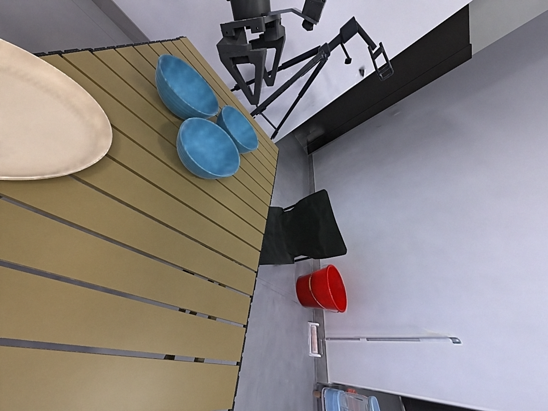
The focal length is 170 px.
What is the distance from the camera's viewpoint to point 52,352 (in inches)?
6.63

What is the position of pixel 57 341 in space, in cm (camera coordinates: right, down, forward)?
(-22.0, 13.8, 17.3)

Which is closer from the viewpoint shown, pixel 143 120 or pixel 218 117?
pixel 143 120

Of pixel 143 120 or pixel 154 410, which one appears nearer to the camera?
pixel 154 410

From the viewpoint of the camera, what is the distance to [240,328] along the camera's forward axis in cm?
33.0

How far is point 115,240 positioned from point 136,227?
30 millimetres

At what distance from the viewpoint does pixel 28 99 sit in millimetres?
219

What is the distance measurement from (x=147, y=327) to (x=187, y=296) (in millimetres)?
61

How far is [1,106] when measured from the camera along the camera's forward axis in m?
0.20

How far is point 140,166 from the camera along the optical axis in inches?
11.73

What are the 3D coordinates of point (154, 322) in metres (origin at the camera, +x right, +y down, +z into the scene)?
(-0.166, 0.162, 0.235)

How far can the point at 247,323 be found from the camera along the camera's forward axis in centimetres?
34.9

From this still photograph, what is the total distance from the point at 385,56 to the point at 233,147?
2.541 ft

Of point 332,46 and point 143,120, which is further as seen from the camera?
point 332,46

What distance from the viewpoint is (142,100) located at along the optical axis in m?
0.35

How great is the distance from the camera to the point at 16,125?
203mm

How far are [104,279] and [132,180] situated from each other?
0.493ft
